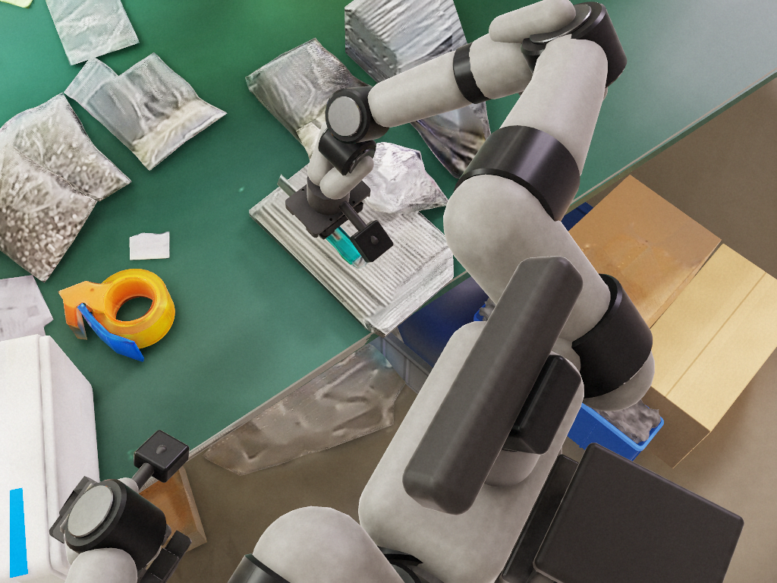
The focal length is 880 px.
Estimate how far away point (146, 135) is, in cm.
140.8
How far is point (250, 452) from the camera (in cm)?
193.0
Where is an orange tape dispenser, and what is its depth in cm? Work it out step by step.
Position in the image: (105, 323)
Endpoints: (73, 332), (173, 304)
Apparent size = √((173 - 73)² + (332 - 304)²) = 104 px
Real size ≈ 14.6 cm
Distance = focal length × real size / apparent size = 880 × 14.6 / 104 = 123.5 cm
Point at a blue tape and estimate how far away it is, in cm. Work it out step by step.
Position in the image: (16, 508)
Endpoints: (18, 488), (18, 576)
Apparent size = 576 - 488 = 88 px
Real size ≈ 9.6 cm
Distance = focal length × real size / apparent size = 880 × 9.6 / 88 = 96.0 cm
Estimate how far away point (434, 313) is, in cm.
207.9
